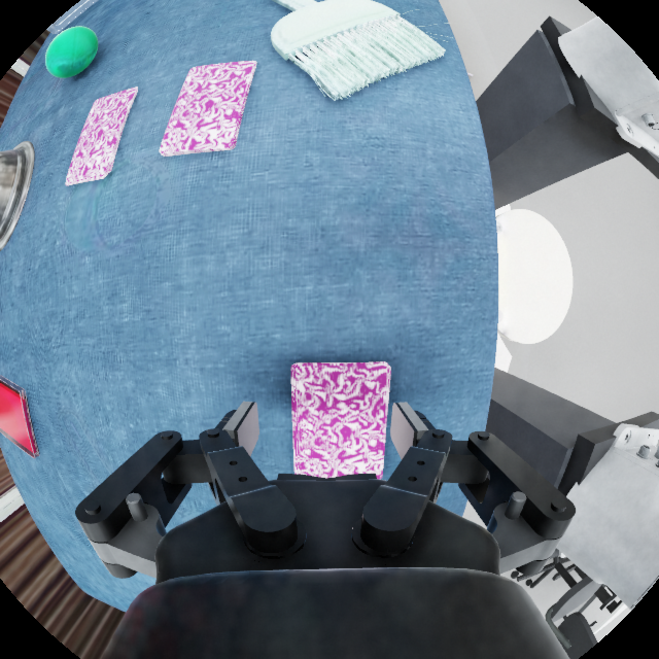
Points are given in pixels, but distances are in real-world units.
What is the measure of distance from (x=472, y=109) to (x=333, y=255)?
167mm

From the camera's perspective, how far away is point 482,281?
0.170 m

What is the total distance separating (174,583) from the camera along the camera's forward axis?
0.070 ft

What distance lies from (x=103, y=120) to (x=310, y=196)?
21.0 cm

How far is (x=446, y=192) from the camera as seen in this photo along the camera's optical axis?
0.163 metres

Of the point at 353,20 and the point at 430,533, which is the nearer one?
the point at 430,533

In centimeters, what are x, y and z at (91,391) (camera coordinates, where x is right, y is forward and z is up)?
(-19.8, 17.4, -5.2)

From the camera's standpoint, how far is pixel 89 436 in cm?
17.8

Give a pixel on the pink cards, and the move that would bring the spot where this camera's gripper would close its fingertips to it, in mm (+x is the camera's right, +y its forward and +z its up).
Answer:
(215, 124), offset (-76, 1, 190)

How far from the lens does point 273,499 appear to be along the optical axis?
0.186 ft

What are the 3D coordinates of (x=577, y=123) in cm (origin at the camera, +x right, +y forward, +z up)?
(28.8, 17.6, 24.0)

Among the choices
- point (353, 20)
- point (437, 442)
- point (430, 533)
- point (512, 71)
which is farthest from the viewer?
point (512, 71)

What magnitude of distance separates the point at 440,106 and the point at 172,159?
0.199 meters

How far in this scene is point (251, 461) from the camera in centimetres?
7.6

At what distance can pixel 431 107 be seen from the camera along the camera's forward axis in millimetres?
155

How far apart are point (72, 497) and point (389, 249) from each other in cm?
41.0

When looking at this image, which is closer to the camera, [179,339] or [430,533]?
[430,533]

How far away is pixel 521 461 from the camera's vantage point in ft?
0.246

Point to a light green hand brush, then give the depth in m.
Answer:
[365,58], 0.142 m
